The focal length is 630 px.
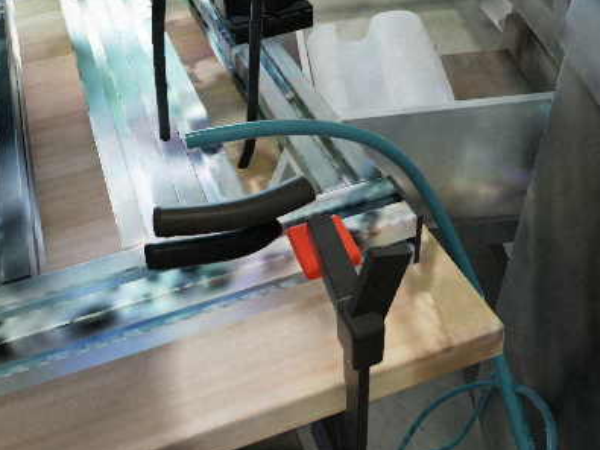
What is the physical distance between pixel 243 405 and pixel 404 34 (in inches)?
25.65

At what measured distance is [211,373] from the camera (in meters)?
0.309

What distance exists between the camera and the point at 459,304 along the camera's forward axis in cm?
33.4

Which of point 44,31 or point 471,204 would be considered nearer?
point 44,31

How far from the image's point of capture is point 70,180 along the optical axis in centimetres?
41.9

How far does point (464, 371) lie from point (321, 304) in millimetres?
844

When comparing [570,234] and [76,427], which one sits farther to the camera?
[570,234]

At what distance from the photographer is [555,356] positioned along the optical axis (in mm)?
659

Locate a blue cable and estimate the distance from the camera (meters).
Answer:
(330, 128), 0.331 meters

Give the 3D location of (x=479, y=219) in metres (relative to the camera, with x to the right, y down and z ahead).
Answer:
(0.219, -0.007, 0.794)

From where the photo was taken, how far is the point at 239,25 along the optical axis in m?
0.449

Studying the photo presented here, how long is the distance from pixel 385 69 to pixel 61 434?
0.642 meters

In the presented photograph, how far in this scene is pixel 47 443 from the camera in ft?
0.937

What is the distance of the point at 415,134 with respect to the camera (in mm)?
698

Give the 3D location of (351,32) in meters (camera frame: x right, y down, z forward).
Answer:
(0.097, -0.365, 1.197)

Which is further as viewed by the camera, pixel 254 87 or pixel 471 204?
pixel 471 204

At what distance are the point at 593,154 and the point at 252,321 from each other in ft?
1.194

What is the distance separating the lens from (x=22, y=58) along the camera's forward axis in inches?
21.35
